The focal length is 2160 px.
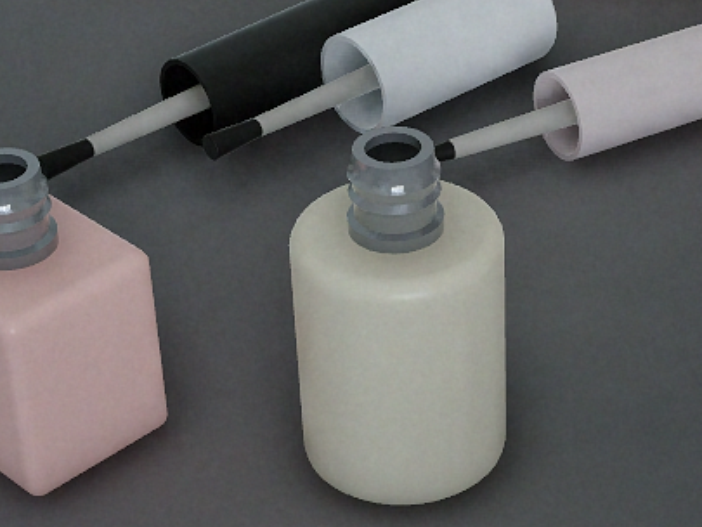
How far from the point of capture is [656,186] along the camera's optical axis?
0.37m

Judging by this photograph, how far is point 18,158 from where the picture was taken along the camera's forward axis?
301mm

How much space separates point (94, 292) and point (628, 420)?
0.263 ft

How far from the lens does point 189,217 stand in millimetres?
366

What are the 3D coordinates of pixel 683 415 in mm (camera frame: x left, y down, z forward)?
(-49, 22, 316)

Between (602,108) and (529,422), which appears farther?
(602,108)

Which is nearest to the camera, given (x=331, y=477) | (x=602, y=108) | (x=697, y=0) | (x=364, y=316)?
(x=364, y=316)

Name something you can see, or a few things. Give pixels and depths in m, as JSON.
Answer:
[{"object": "pale pink brush cap", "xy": [685, 78], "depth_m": 0.372}, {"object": "white brush cap", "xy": [383, 61], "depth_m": 0.373}, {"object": "pink square bottle", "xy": [40, 394], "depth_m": 0.298}, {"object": "cream bottle", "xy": [425, 396], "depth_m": 0.290}]

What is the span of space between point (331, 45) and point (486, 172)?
36 mm

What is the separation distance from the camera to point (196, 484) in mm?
308

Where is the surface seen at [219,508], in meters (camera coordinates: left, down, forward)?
(0.018, 0.034, 0.304)

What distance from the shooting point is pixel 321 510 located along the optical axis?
0.30 meters

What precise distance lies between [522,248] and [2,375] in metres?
0.10

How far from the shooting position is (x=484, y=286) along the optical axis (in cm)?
28.6

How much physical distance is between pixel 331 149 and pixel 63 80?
0.06 metres

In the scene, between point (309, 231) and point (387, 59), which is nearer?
point (309, 231)

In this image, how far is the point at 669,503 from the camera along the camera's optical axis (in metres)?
0.30

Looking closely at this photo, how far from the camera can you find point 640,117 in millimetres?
370
